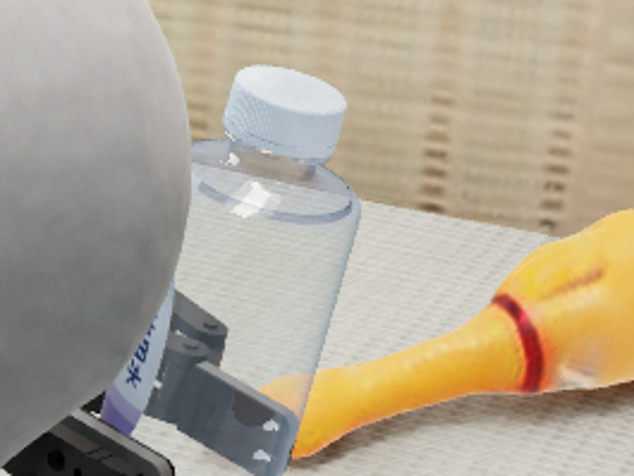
The extra depth of the point at <632, 34> over the point at <20, 393> is 0.95 meters.
The distance between the camera and the point at <345, 127> comes out to 1.49 meters.
The depth of the point at <190, 20> is 1.47 meters.
From where the picture was taken, the point at <245, 56> is about 1.48 meters away.
Along the camera's viewing axis, the point at <379, 27> is 1.46 meters out.
The scene depth at the point at <266, 118> is 0.77 meters.
